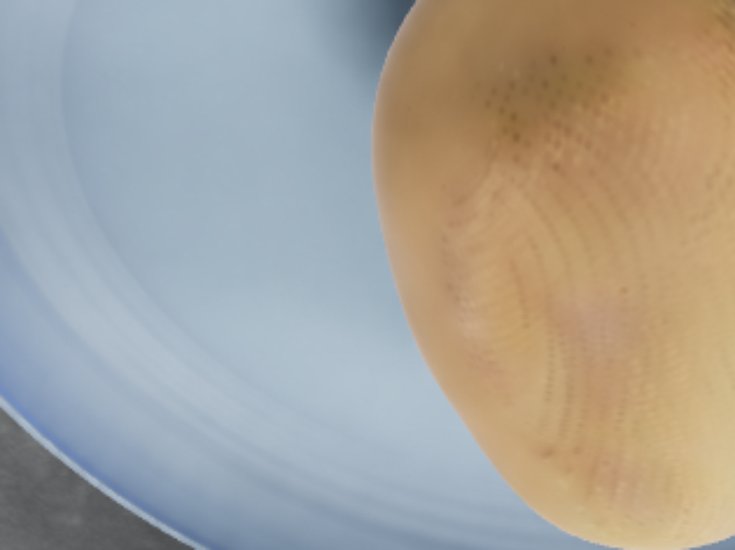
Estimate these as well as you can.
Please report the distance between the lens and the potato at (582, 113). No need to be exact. 16 centimeters
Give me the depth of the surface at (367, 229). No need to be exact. 25 centimeters
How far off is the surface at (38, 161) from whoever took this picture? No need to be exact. 26 centimeters
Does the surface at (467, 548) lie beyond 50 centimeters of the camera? No
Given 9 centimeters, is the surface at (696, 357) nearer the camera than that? No
